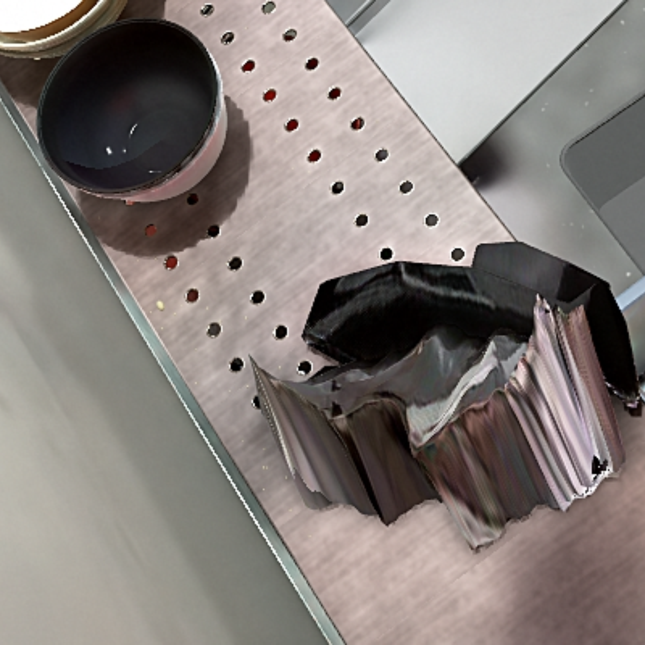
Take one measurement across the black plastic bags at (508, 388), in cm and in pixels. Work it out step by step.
Real span ≈ 26.8 cm
Opposite edges: (275, 440), (635, 361)
Span in the image = √((635 - 275)² + (440 - 361)²) = 369 px
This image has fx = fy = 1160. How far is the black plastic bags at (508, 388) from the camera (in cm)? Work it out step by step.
Depth = focal length · real span / span in the image = 1160 · 26.8 / 369 = 84.2 cm
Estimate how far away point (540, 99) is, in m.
1.75
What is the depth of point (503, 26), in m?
1.83
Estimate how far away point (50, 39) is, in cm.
93.7
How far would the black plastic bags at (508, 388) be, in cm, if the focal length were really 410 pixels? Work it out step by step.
Depth = focal length · real span / span in the image = 410 · 26.8 / 369 = 29.8 cm
